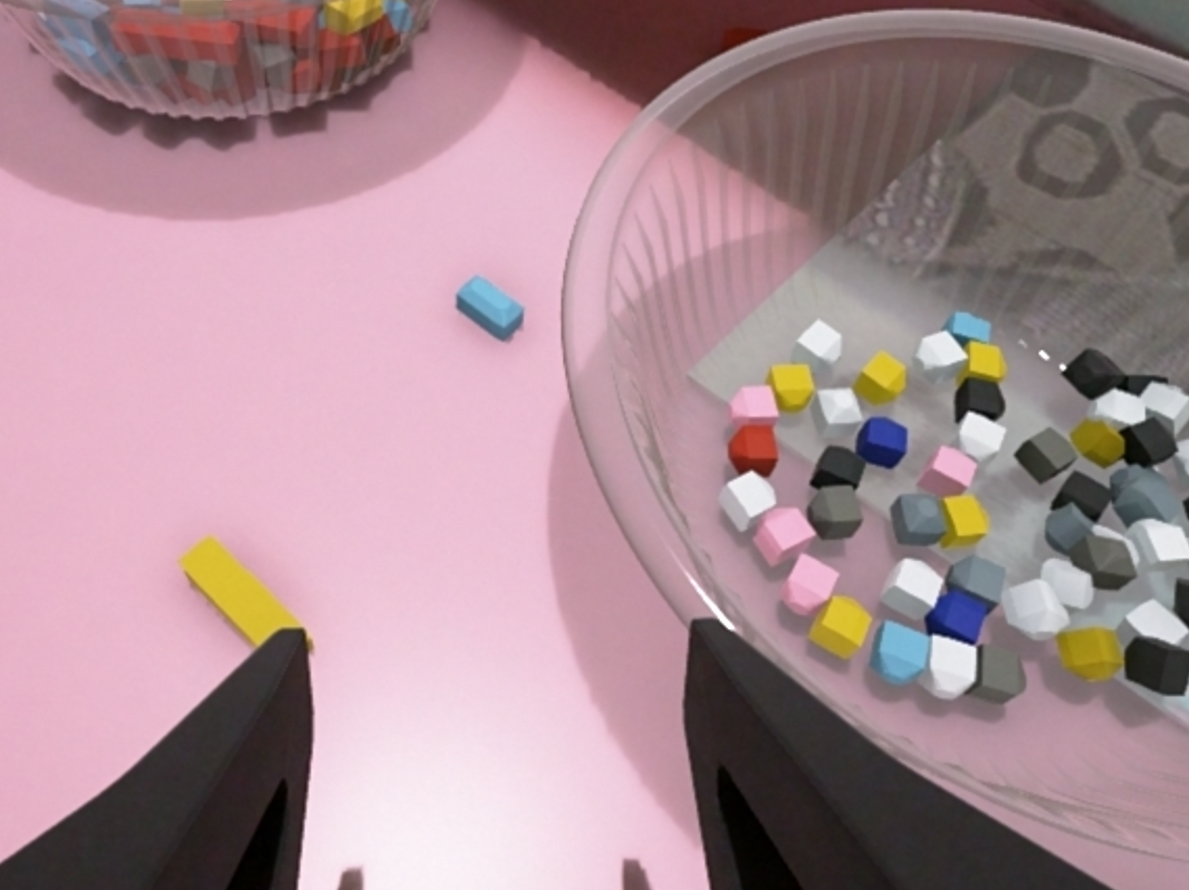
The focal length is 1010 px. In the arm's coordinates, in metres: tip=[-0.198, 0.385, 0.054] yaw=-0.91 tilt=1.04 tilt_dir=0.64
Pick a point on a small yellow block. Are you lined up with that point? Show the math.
Small yellow block: pixel (240, 599)
Where the gripper would land if it went straight down: (479, 815)
Offset right in the picture ≈ -0.044 m
Offset up in the picture ≈ 0.035 m
Picture right, in the arm's axes = (cos(yaw), sin(yaw)) = (cos(-0.91), sin(-0.91)) = (0.614, -0.790)
Picture up, in the arm's axes = (-sin(yaw), cos(yaw)) = (0.790, 0.614)
Move = offset right · picture right + offset up · picture up = -0.044 · (0.614, -0.790) + 0.035 · (0.790, 0.614) = (0.001, 0.056) m
New position = tip + move = (-0.198, 0.385) + (0.001, 0.056) = (-0.197, 0.441) m
Length of the move = √(0.001² + 0.056²) = 0.056 m
Lined up (within 0.02 m)? 0.056 ≥ 0.02, so no
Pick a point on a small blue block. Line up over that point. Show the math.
Small blue block: pixel (482, 292)
Where the gripper would land if it went straight down: (479, 815)
Offset right in the picture ≈ 0.001 m
Offset up in the picture ≈ 0.106 m
Picture right, in the arm's axes = (cos(yaw), sin(yaw)) = (cos(-0.91), sin(-0.91)) = (0.614, -0.790)
Picture up, in the arm's axes = (-sin(yaw), cos(yaw)) = (0.790, 0.614)
Move = offset right · picture right + offset up · picture up = 0.001 · (0.614, -0.790) + 0.106 · (0.790, 0.614) = (0.084, 0.064) m
New position = tip + move = (-0.198, 0.385) + (0.084, 0.064) = (-0.114, 0.449) m
Length of the move = √(0.084² + 0.064²) = 0.106 m
Lined up before moving (within 0.02 m)? 0.106 ≥ 0.02, so no
